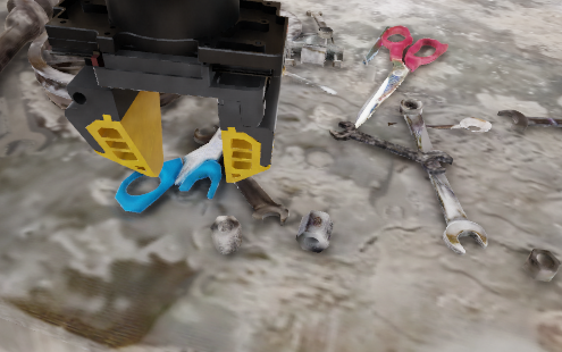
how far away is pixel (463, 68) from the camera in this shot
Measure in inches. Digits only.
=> 18.2
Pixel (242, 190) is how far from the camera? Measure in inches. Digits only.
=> 12.3
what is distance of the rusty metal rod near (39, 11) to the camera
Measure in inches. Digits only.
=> 18.6
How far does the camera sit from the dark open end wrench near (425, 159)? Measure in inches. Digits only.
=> 13.0
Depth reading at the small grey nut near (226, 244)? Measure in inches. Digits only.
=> 10.6
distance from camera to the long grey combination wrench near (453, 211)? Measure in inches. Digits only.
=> 11.6
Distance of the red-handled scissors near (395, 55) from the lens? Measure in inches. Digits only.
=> 18.0
